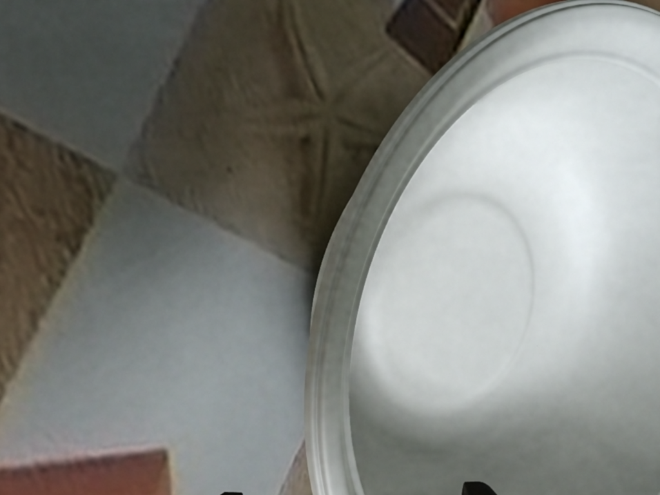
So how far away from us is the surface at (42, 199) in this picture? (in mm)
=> About 142 millimeters from the camera.
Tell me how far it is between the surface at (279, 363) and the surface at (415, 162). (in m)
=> About 0.061 meters apart.
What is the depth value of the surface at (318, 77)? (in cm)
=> Roughly 16.9 centimeters from the viewpoint.
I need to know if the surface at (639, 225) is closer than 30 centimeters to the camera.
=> Yes
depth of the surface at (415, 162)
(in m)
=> It's 0.136 meters away.
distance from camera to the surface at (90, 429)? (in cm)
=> Close to 15.4 centimeters.
